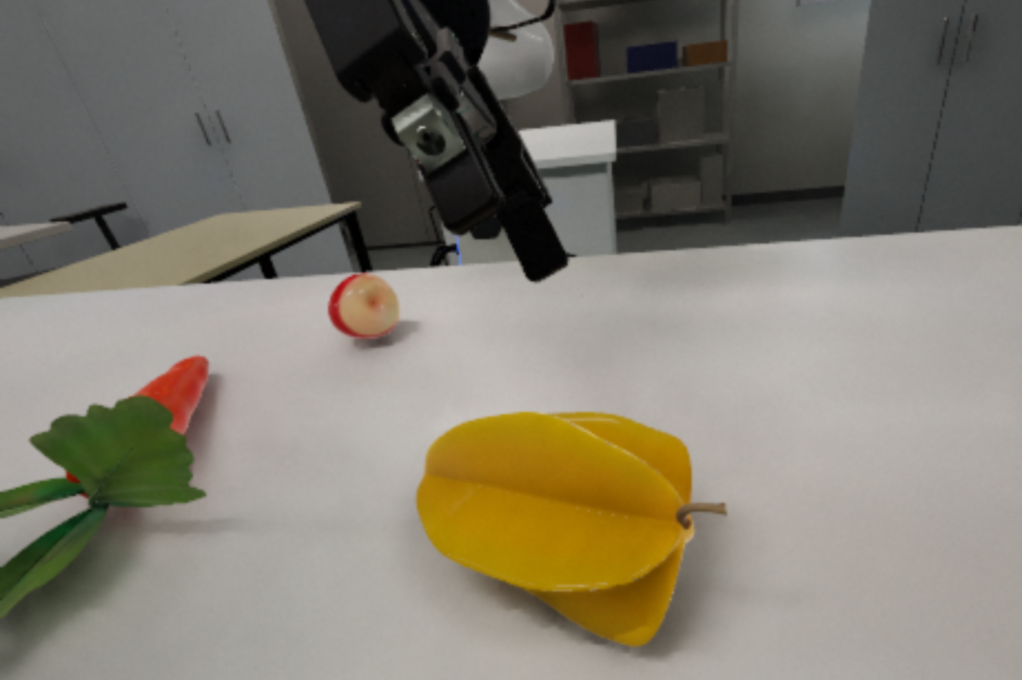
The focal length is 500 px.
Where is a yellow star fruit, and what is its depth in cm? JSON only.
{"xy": [597, 499], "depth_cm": 17.4}
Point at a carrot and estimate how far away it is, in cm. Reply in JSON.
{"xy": [149, 470], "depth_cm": 23.0}
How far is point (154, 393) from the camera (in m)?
0.314
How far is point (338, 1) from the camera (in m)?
0.155
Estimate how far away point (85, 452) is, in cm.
21.7
